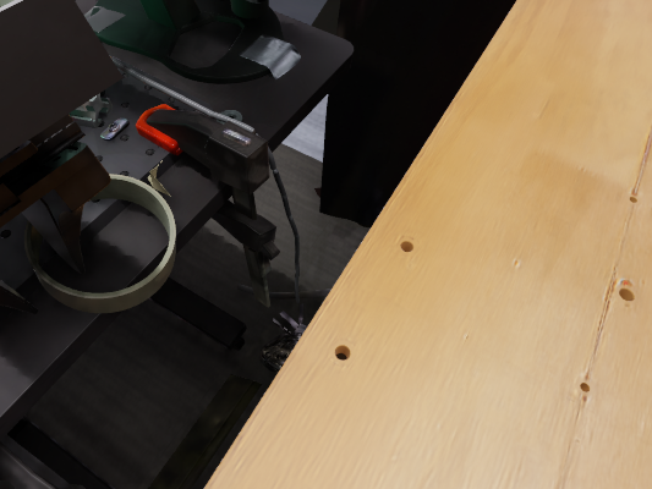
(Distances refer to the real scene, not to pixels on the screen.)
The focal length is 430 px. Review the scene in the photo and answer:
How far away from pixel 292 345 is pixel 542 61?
83.1cm

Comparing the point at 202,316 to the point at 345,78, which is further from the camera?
the point at 202,316

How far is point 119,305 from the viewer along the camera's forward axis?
251 mm

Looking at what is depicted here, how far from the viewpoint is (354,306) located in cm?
25.0

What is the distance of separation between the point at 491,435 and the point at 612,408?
6.7 centimetres

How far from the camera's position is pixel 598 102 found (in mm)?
355

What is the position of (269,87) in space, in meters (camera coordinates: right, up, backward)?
(-0.048, 0.134, -0.369)

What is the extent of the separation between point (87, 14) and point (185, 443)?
0.800m

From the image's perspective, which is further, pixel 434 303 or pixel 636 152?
pixel 636 152

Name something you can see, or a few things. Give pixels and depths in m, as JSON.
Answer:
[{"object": "tape roll", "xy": [138, 294], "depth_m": 0.252}]

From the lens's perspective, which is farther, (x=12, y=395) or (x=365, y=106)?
(x=365, y=106)

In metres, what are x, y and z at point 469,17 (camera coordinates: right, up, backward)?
(0.242, 0.384, -0.741)

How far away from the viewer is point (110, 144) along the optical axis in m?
0.310

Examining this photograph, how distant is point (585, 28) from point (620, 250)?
0.247m

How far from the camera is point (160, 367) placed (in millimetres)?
1068

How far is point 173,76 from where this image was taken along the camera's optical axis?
0.370m

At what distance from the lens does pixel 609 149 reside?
0.327 meters

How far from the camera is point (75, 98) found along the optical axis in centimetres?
11.2
